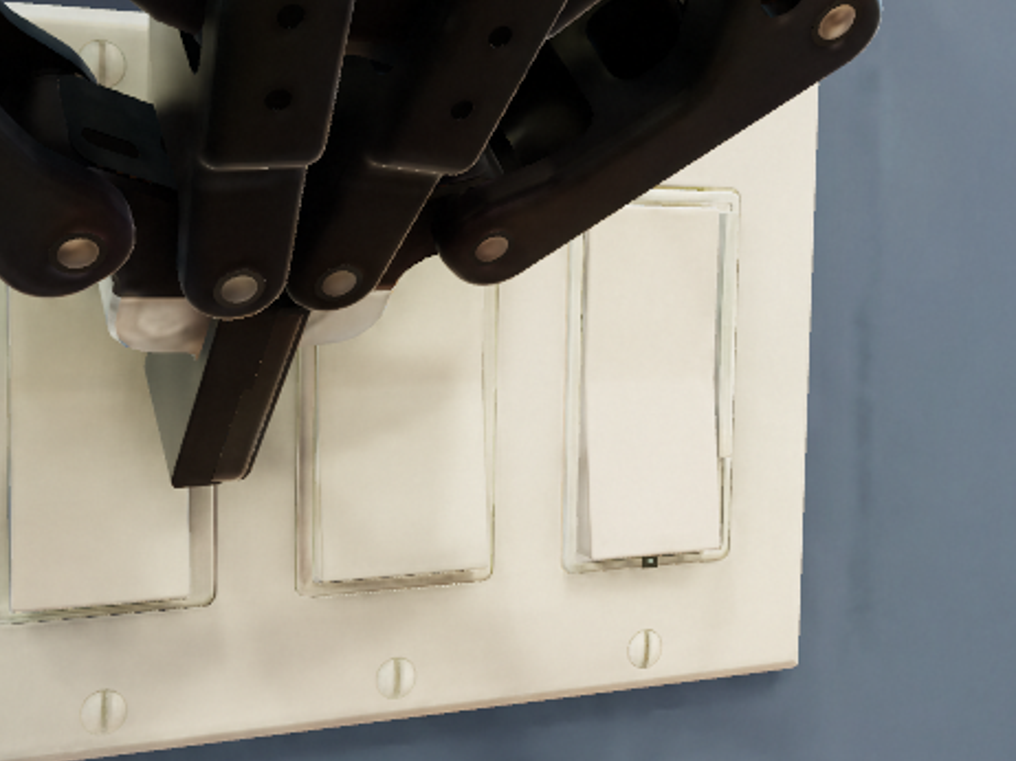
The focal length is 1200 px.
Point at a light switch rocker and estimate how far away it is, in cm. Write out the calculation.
Location: (656, 377)
Edge pixels: (646, 207), (648, 556)
Apparent span = √((648 - 646)² + (556 - 207)²) = 349 px
Real span ≈ 6.0 cm
Distance = focal length · real span / apparent span = 1200 · 6.0 / 349 = 20.6 cm
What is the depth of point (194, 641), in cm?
18.7
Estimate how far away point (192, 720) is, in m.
0.187
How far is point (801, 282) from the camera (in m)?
0.221
